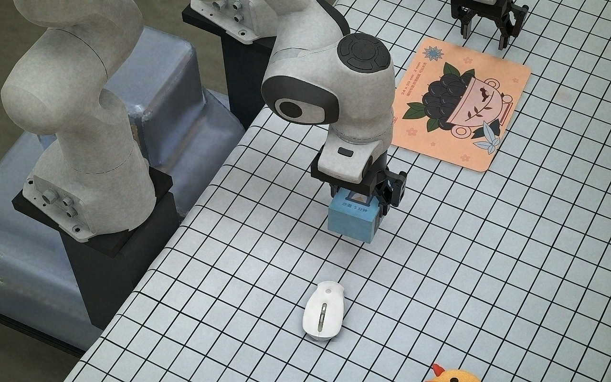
<question>How broad is the white mouse at (322, 302)? Tell me briefly.</question>
<answer>The real width of the white mouse at (322, 302) is roughly 0.2 feet.</answer>
<question>Measure longest side of the white mouse at (322, 302). Tell me briefly.</question>
<answer>The longest measurement of the white mouse at (322, 302) is around 0.3 feet.</answer>
<question>Say the depth of the orange mousepad. Tell me briefly.</question>
<answer>The z-distance from the camera to the orange mousepad is 6.5 feet.</answer>
